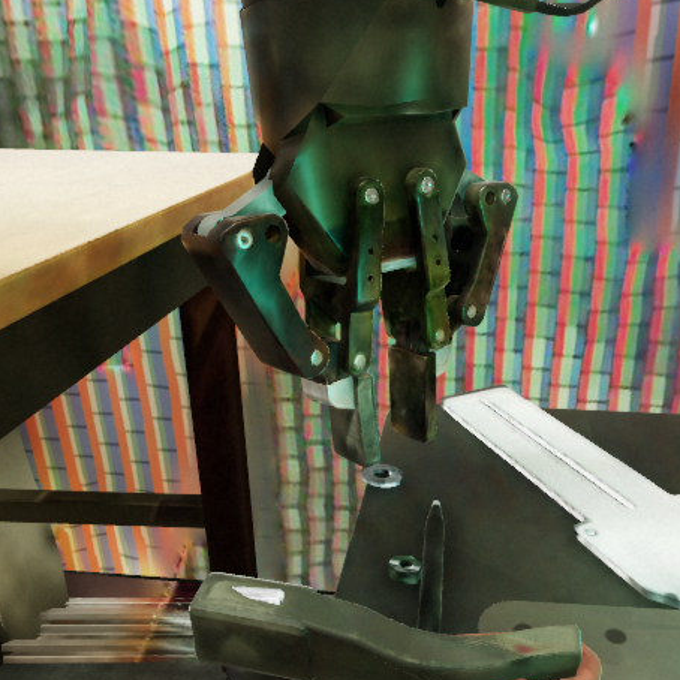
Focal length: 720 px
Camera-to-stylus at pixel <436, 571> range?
~22.8cm

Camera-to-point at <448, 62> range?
~22.5cm

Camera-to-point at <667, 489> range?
~27.8cm

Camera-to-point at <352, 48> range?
~21.4cm

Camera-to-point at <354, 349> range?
~25.3cm

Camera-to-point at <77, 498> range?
~77.2cm

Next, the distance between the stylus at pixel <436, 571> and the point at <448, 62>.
~16.0cm

